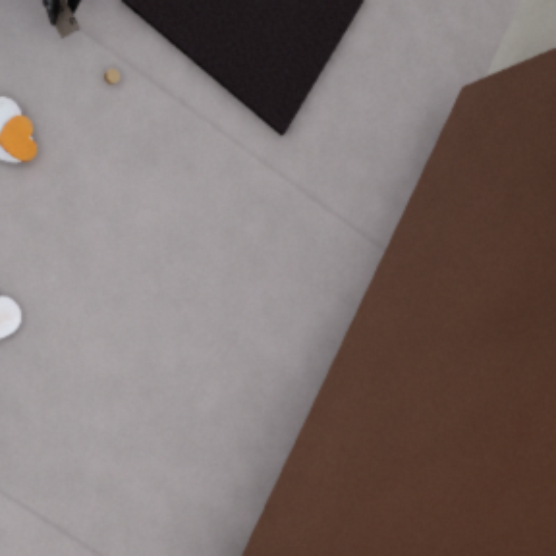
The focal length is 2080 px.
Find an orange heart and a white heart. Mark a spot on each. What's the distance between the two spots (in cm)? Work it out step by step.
Orange heart: pixel (14, 130), depth: about 268.7 cm
White heart: pixel (0, 319), depth: about 263.9 cm
Gap across the image: about 24.5 cm
Depth gap = 268.7 - 263.9 = 4.8 cm
Straight-line distance = sqrt(gap across the image^2 + depth gap^2) = sqrt(24.5^2 + 4.8^2) = 25.0 cm
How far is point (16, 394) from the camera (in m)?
2.640
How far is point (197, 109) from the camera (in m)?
2.829
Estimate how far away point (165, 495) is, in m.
2.707
